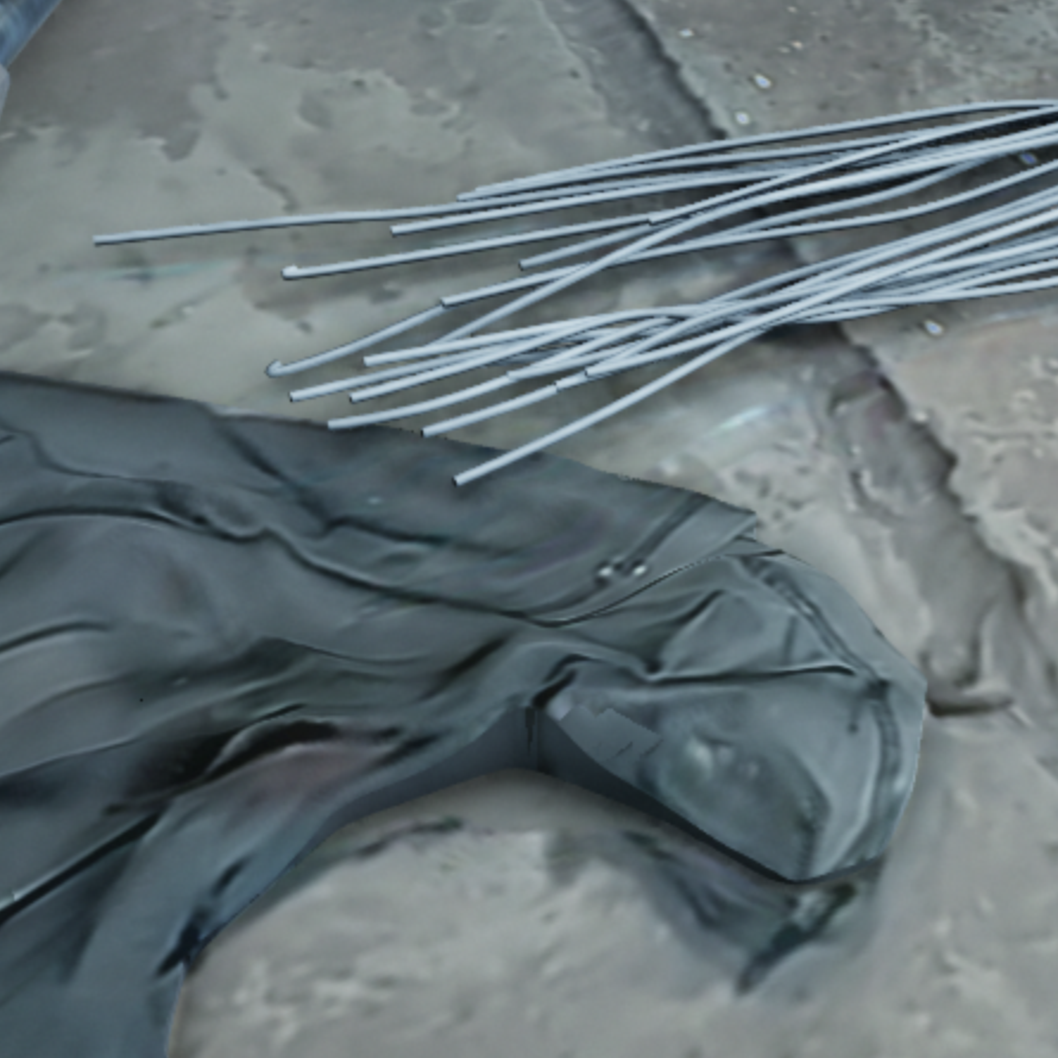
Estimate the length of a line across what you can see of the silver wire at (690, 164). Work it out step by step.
Real size: about 16.5 cm
Edges: (457, 195), (936, 132)
Size in the image = sqrt((936 - 457)^2 + (195 - 132)^2) = 483 px
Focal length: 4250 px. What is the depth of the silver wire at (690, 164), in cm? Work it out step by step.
Depth = focal length * real size / size in the image = 4250 * 16.5 / 483 = 145.2 cm
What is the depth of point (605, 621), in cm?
124.6
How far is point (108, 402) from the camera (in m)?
1.34
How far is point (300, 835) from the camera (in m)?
1.18
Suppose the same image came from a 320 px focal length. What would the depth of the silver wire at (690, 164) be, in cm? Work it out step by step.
Depth = focal length * real size / size in the image = 320 * 16.5 / 483 = 10.9 cm
